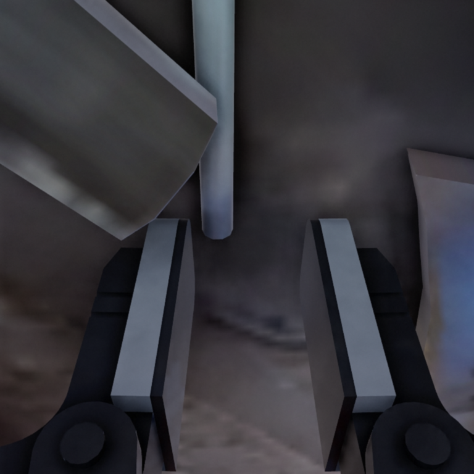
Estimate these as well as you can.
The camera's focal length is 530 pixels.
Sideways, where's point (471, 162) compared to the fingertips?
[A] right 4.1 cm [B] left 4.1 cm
[A]
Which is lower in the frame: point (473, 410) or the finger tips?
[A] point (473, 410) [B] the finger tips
[A]
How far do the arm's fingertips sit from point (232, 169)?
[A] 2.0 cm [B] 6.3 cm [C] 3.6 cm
[A]
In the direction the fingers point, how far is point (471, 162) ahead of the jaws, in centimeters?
1.6 cm
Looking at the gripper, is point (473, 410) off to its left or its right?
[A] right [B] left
[A]
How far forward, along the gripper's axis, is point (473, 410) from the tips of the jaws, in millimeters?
9 mm
